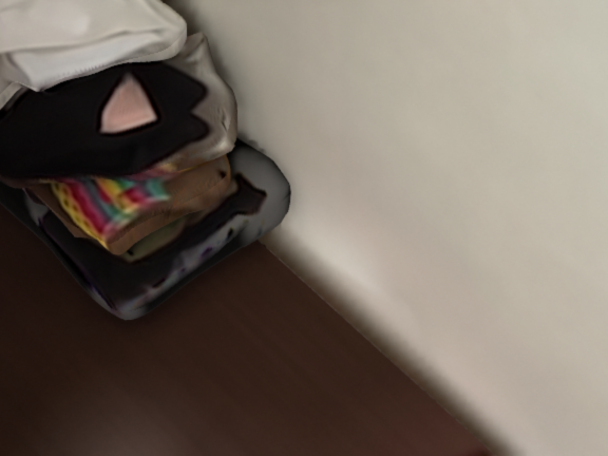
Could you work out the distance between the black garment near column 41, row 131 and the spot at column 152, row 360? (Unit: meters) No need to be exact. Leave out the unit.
0.2
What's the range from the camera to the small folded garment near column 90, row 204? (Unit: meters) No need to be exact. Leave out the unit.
1.3
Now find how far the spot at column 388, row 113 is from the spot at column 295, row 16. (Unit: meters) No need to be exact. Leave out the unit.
0.1
